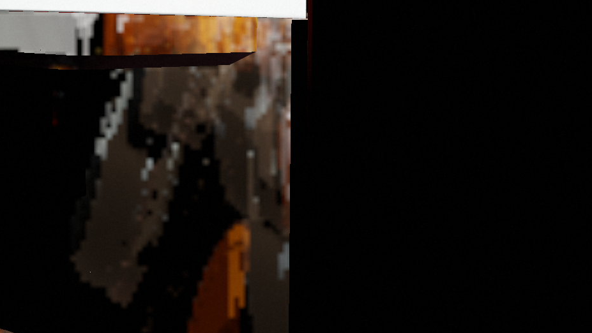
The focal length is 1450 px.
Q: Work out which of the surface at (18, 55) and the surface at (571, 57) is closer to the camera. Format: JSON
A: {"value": "surface at (571, 57)"}
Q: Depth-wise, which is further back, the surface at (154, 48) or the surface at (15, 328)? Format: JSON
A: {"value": "surface at (15, 328)"}
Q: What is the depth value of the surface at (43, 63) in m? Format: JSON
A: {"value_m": 1.83}
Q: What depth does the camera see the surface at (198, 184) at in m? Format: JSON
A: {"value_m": 2.21}
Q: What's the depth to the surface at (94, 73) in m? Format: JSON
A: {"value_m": 2.38}
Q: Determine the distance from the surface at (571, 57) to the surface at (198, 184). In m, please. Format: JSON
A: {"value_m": 1.24}
